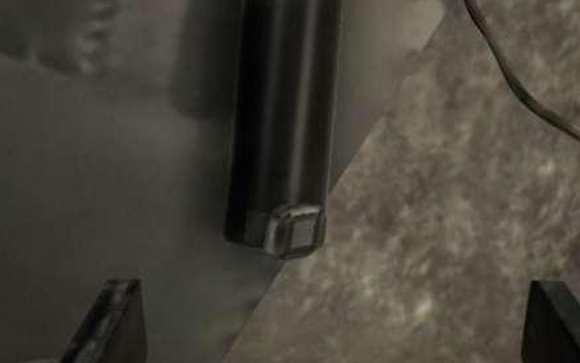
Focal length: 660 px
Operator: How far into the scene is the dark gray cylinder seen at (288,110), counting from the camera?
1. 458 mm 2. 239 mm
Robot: 2.
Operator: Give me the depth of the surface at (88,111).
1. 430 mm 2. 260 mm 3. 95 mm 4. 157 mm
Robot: 2.
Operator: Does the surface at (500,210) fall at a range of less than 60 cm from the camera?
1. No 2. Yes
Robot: 1.
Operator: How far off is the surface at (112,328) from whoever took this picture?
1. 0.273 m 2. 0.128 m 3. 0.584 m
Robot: 2.
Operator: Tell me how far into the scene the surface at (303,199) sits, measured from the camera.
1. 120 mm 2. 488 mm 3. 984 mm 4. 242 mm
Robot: 4.
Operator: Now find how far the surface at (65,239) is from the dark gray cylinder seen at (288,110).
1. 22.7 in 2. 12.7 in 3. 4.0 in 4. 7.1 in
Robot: 3.
